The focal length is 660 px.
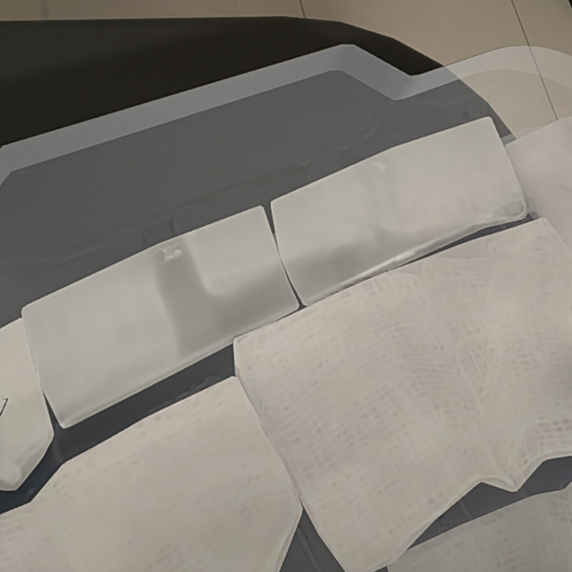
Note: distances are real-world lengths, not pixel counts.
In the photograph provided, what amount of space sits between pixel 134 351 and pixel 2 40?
12.3cm

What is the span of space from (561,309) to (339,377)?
0.075m

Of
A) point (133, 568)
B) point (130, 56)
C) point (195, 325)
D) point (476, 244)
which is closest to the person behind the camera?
point (133, 568)

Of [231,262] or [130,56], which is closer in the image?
[231,262]

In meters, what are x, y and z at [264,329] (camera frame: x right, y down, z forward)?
(-0.006, 0.012, 0.176)

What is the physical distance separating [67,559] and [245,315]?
0.071m

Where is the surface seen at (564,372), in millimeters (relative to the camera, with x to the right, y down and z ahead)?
(80, 25, 191)

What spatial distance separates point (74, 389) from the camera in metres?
0.160

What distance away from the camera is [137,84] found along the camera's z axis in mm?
222

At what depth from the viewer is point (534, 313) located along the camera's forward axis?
7.76 inches

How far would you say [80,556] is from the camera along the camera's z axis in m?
0.149

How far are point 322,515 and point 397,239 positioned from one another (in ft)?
0.263

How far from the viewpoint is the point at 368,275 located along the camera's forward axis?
7.42 inches

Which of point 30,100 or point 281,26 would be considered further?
point 281,26

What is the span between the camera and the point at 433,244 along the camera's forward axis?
7.74 inches

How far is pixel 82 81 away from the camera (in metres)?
0.218

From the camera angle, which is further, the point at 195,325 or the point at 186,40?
the point at 186,40

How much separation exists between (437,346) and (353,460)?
4.1 centimetres

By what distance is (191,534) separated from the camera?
15.5cm

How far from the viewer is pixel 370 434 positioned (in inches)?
6.84

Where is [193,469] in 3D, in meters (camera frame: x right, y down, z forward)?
(-0.022, 0.045, 0.160)

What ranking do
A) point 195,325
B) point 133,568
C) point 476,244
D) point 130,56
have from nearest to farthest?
1. point 133,568
2. point 195,325
3. point 476,244
4. point 130,56

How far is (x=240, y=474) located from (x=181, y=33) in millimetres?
155
